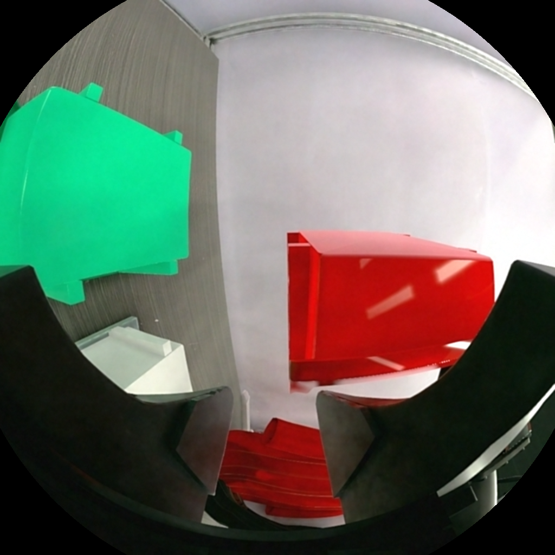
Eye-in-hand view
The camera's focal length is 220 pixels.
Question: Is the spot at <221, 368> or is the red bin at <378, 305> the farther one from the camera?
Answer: the spot at <221, 368>

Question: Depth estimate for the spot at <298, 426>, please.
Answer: 34.4 centimetres

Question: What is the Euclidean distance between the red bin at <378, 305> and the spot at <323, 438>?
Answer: 6.8 centimetres

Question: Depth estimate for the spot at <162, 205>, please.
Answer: 14.0 centimetres

